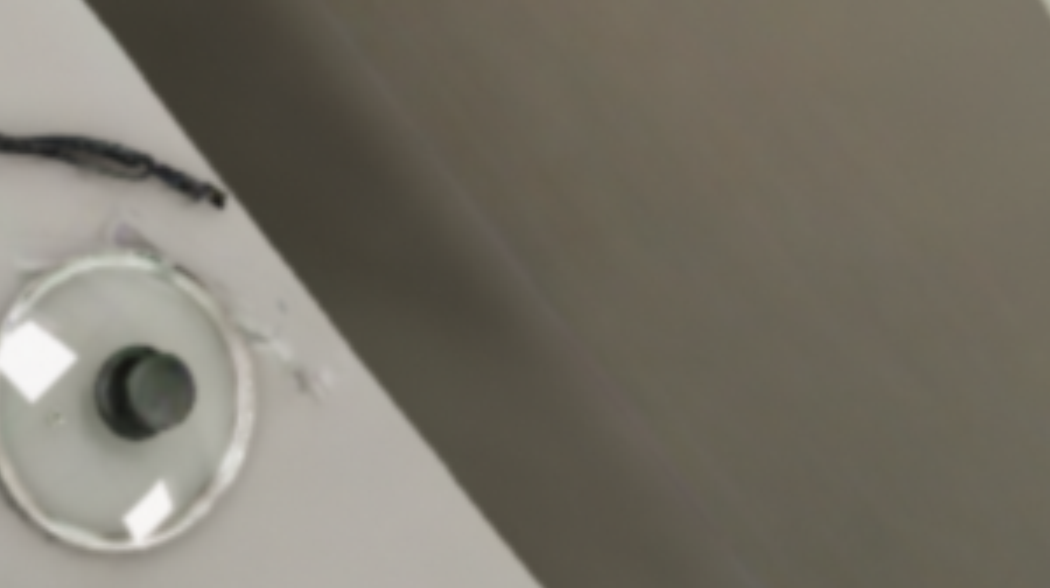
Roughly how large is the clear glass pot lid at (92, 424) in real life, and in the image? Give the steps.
Physical size ≈ 19.4 cm
Opposite edges: (17, 500), (220, 297)
Size in pixels = √((220 - 17)² + (500 - 297)²) = 287 px
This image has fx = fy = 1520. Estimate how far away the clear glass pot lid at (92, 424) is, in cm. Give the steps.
Distance = focal length · physical size / size in pixels = 1520 · 19.4 / 287 = 102.7 cm
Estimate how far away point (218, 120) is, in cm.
172.9
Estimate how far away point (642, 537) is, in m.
1.740
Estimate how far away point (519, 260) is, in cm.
155.4
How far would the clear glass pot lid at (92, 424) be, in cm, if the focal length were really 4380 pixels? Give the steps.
Distance = focal length · physical size / size in pixels = 4380 · 19.4 / 287 = 296.1 cm
